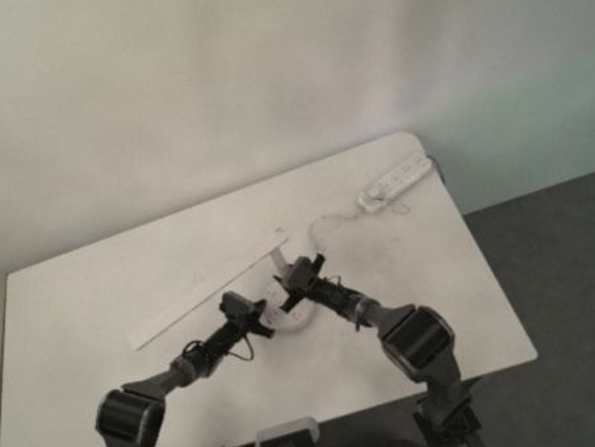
Depth to the white desk lamp at (196, 295), please.
A. 0.86 meters
B. 1.66 meters
=> A
Between the white power strip at (394, 176) and the white desk lamp at (196, 295), how far is it?
A. 0.34 meters
B. 0.08 meters
C. 0.17 meters
D. 0.70 meters
=> D
Calculate the distance from pixel (268, 55) to pixel (51, 267).
A. 0.99 meters
B. 1.87 meters
=> A
What's the depth of the white power strip at (394, 176) in this frame?
A. 1.28 meters
B. 3.80 meters
C. 2.21 meters
D. 0.75 meters
=> A
Find the distance between pixel (185, 255) and the camera.
A. 1.32 meters
B. 0.75 meters
C. 0.42 meters
=> A
Tell me which of pixel (268, 55) and pixel (540, 67) sits nearer to the lens.
A. pixel (540, 67)
B. pixel (268, 55)
=> B
distance pixel (540, 67) and pixel (554, 364)
A. 1.08 meters
B. 2.12 meters
=> A
